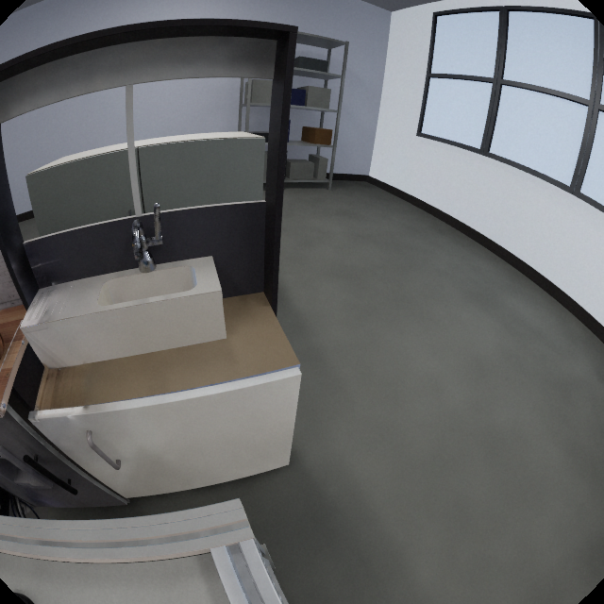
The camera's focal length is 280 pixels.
From where the picture was taken, the dark grey appliance door at pixel (x=60, y=484) is about 0.310 metres away.
The camera's distance to point (x=448, y=574) is greater than its distance to the white cupboard door at pixel (x=113, y=437) by 0.063 metres.
The distance from the camera to point (x=287, y=587) is 0.415 metres.
For point (x=420, y=395) versus point (x=254, y=59), closer to the camera is point (x=254, y=59).
Of point (x=221, y=411) and point (x=254, y=572), the one sitting further away is point (x=221, y=411).
The estimated depth of point (x=219, y=183) from the camera is 0.904 metres.
The estimated distance from the white cupboard door at pixel (x=113, y=437) to the dark grey appliance door at pixel (x=60, y=484) is 0.196 metres.
